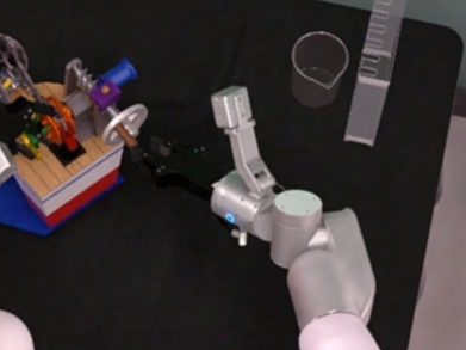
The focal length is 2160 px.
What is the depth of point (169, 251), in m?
2.977
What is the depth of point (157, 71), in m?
3.098
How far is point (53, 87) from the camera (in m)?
2.940
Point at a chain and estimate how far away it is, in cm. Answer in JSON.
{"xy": [32, 90], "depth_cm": 287.3}
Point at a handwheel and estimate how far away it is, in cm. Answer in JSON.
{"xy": [110, 137], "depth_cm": 282.4}
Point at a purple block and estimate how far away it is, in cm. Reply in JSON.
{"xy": [99, 96], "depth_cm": 281.7}
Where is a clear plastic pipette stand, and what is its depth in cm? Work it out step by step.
Location: (380, 55)
Edge pixels: (361, 62), (391, 68)
Apparent size = √((391 − 361)² + (68 − 62)²) = 31 px
Real size ≈ 4.2 cm
Depth = focal length × real size ÷ apparent size = 2160 × 4.2 ÷ 31 = 292.6 cm
